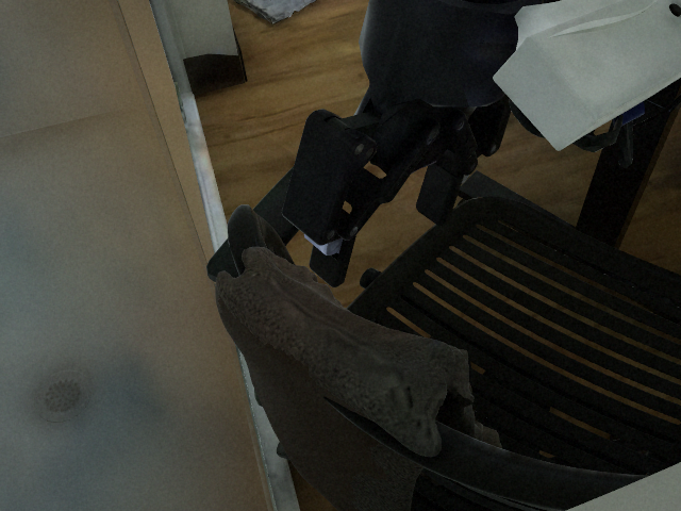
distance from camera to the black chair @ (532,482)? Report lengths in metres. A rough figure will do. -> That's 0.42 metres.
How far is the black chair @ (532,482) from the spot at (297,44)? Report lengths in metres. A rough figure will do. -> I get 1.78 metres.
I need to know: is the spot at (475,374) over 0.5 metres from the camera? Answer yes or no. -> Yes.
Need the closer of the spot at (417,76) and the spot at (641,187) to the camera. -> The spot at (417,76) is in front.
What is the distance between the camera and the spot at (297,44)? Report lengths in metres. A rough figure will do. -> Depth: 2.04 metres.
